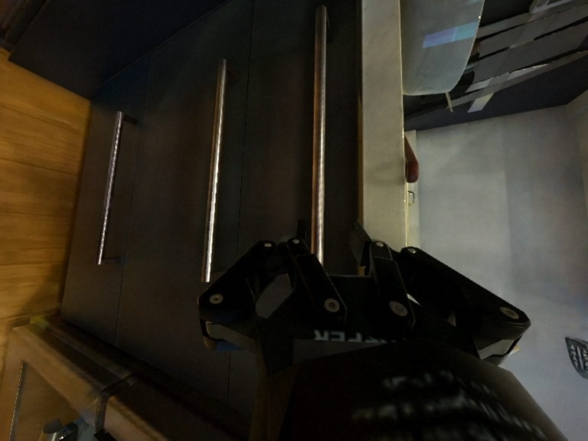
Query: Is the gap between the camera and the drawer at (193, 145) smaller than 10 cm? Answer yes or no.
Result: no
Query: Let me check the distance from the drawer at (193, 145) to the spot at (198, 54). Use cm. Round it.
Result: Straight line: 19 cm.
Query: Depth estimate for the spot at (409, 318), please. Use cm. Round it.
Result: Maybe 7 cm.
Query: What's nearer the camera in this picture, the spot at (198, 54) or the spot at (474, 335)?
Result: The spot at (474, 335) is the nearer one.
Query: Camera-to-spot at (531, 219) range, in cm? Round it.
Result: It's about 59 cm away.
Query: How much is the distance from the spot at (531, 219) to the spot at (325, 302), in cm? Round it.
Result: They're about 90 cm apart.
